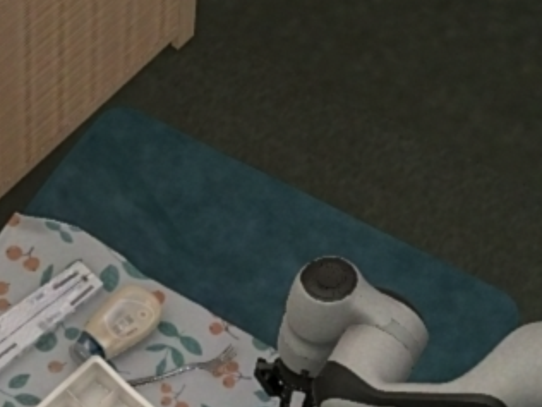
- Which is at a greater distance from the camera, the cream bottle seen at <139, 311> or the point at <78, 21>?
A: the point at <78, 21>
B: the cream bottle seen at <139, 311>
- A
- please estimate depth for the point at <126, 217>
A: 2.56 m
B: 4.09 m
- B
- Who is nearer to the camera, the point at <148, 287> or the point at <67, 71>?
A: the point at <148, 287>
B: the point at <67, 71>
- A
- What's the distance to the point at <117, 188> from the camera position?
A: 7.65 m
B: 4.12 m
C: 14.20 m
- B
- What distance separates the point at <311, 387> from the cream bottle seen at <139, 311>?
A: 0.83 m
B: 0.54 m
- B
